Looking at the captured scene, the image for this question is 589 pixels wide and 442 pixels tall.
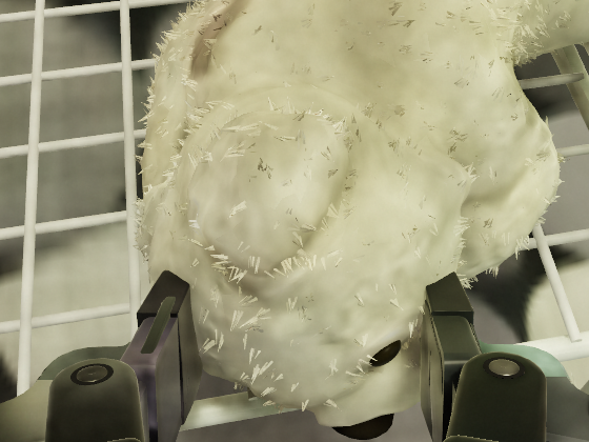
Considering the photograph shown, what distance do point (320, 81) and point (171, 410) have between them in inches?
2.56

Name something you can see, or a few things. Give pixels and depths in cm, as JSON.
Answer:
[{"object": "plush toy", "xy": [333, 176], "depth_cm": 12.0}]

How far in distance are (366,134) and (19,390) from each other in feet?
0.36

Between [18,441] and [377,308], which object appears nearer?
[18,441]

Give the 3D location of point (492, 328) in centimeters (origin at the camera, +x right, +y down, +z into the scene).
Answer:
(9.3, 5.0, 36.2)

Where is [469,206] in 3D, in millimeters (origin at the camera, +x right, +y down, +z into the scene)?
(40, -3, 174)

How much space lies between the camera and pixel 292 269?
12.4 cm

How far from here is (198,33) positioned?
17.0cm

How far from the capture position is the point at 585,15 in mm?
204

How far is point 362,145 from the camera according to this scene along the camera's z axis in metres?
0.13

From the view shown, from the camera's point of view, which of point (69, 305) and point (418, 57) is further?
point (69, 305)

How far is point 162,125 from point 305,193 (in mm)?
79

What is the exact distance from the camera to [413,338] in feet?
0.50

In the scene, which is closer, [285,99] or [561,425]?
[561,425]

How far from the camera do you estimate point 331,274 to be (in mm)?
129

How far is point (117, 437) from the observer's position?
9.7 centimetres

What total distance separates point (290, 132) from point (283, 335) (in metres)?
0.04

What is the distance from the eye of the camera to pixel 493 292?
376mm
